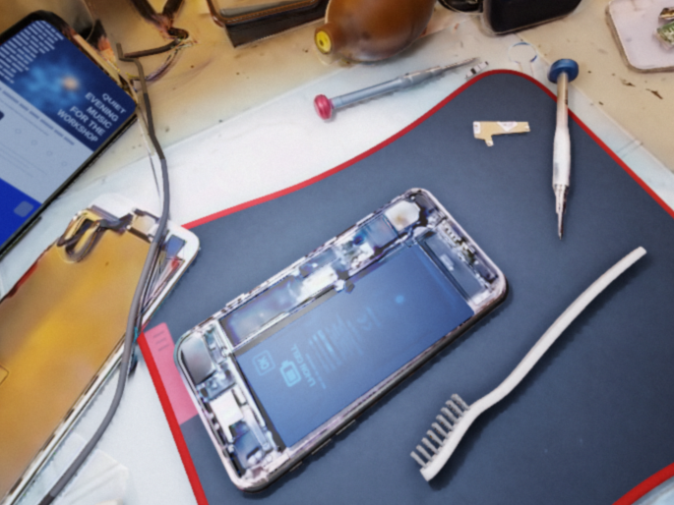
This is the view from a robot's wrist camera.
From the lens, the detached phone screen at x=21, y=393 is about 0.21 meters away.
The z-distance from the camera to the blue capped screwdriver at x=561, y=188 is 0.22 meters.
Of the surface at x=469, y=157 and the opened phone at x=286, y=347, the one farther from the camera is the surface at x=469, y=157.
